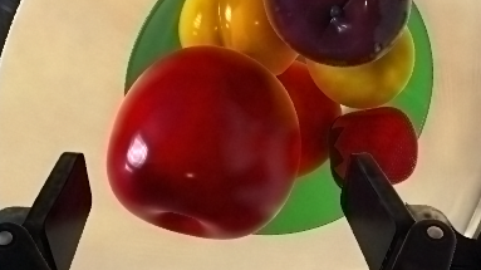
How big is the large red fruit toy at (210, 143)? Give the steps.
Real span ≈ 7.1 cm
Edges: (116, 111), (297, 172)
Span in the image = √((297 - 116)² + (172 - 111)²) = 191 px
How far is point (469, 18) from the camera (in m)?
0.24
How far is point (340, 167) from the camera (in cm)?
16.5
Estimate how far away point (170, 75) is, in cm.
13.5
